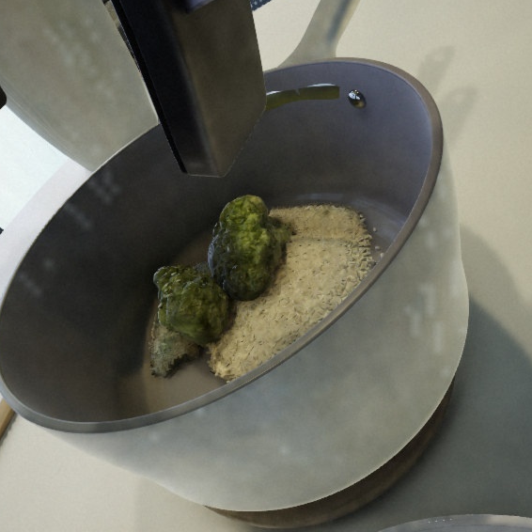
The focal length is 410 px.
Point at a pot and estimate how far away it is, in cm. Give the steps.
Position in the image: (214, 430)
Edges: (71, 445), (449, 154)
Span in the image = sqrt((449 - 71)^2 + (445 - 154)^2) = 477 px
Physical span ≈ 13.3 cm
Depth = focal length * physical span / span in the image = 410 * 13.3 / 477 = 11.4 cm
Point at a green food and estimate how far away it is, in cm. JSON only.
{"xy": [238, 242], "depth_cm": 24.4}
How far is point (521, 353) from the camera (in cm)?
18.5
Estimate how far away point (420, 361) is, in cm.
13.0
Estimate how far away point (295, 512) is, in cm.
17.7
